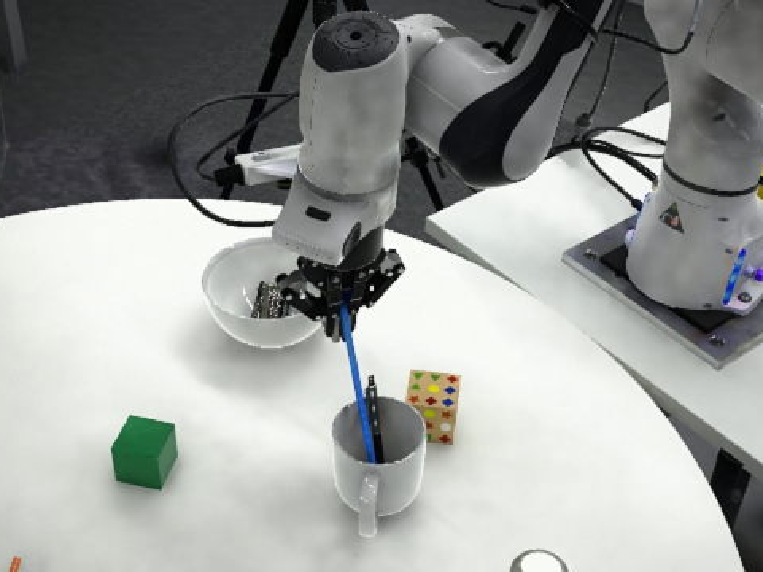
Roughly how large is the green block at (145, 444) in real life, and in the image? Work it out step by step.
Actual size ≈ 6.8 cm
Endpoints: (137, 486), (151, 419)
Apparent size = √((151 - 137)² + (486 - 419)²) = 68 px
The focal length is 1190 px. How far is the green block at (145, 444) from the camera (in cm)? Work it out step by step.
Distance from the camera = focal length × actual size / apparent size = 1190 × 6.8 / 68 = 119.0 cm
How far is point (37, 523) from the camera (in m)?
1.172
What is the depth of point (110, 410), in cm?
129.3
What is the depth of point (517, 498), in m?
1.210
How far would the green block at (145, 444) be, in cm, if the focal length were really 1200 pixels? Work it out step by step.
Distance from the camera = focal length × actual size / apparent size = 1200 × 6.8 / 68 = 120.0 cm
